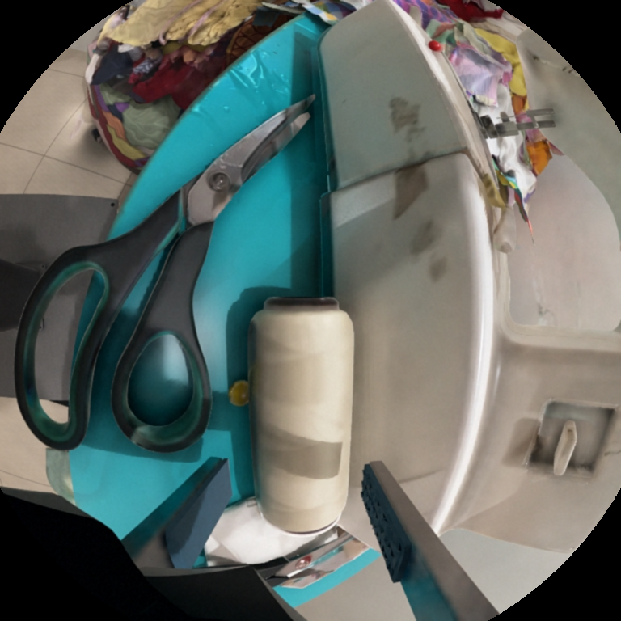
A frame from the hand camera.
For the TCP to aim directly at point (355, 219), the required in-plane correction is three centimetres right and twelve centimetres up.
Viewed through the wrist-mounted camera, point (374, 272) is displaced vertically from the gripper's boresight by nine centimetres up.
The straight-line distance between the gripper tips and point (323, 534) is fourteen centimetres.
Lining my fingers up with point (374, 272) takes a sideways move of four centimetres right.
For the fingertips to be even with point (374, 272), the arm must advance one centimetre.
